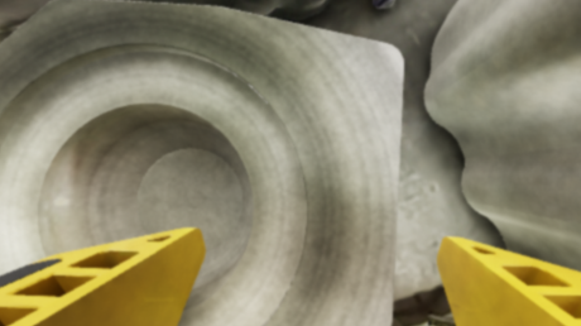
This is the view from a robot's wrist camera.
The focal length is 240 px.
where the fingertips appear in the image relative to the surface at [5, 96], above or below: below
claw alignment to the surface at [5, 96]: left: 11 centimetres, up: 5 centimetres
